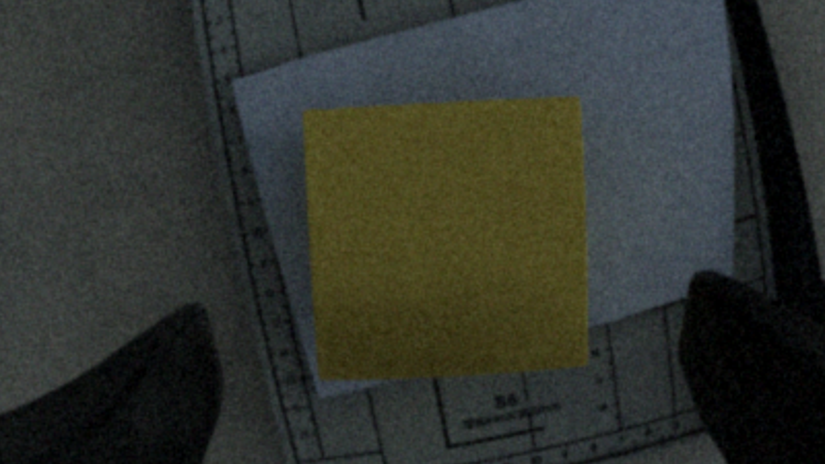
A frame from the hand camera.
estimated 3D distance, the yellow cube located at (504, 287) to the black cutter handle located at (803, 260) (inches) = 4.9
the yellow cube measured width (inches) = 2.4
farther of the black cutter handle and the yellow cube = black cutter handle
